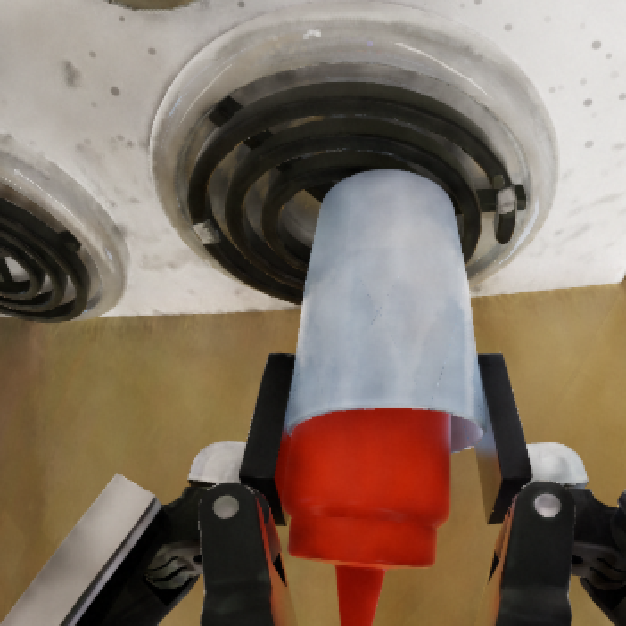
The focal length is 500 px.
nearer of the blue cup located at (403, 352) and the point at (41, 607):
point at (41, 607)
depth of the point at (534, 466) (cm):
9.1
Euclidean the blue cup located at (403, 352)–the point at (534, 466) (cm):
3.5
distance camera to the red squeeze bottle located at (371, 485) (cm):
8.8
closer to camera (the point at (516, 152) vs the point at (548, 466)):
point at (548, 466)
